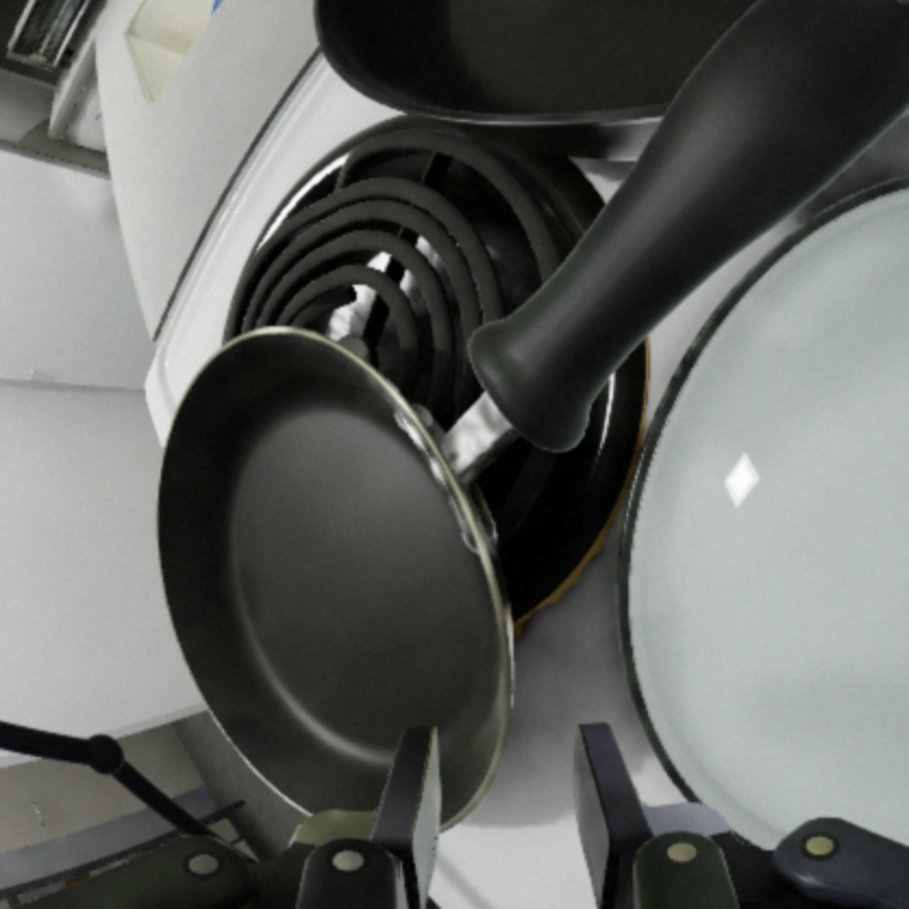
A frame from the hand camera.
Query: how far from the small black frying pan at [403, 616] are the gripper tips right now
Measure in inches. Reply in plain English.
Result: The separation between the fingertips and the small black frying pan at [403, 616] measures 3.8 inches.
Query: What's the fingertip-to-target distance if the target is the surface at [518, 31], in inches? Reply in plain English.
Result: The straight-line distance between the gripper tips and the surface at [518, 31] is 9.1 inches.
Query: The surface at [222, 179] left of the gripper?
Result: yes
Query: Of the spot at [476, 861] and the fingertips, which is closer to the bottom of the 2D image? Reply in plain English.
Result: The spot at [476, 861] is closer to the bottom edge than the fingertips.
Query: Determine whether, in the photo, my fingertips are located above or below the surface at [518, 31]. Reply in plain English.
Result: The fingertips appear below the surface at [518, 31] in the photo.
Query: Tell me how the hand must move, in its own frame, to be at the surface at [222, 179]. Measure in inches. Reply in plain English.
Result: In the end effector's frame, the offset from the fingertips to the surface at [222, 179] is 7.0 inches left, 9.2 inches up and 7.1 inches forward.
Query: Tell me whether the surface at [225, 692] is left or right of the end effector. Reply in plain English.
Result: For alignment with the surface at [225, 692], the direction of travel is left.
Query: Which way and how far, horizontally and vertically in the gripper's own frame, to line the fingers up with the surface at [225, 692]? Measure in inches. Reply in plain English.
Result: The alignment correction needed for the surface at [225, 692] in the tool frame is 5.4 inches left and 2.5 inches down.
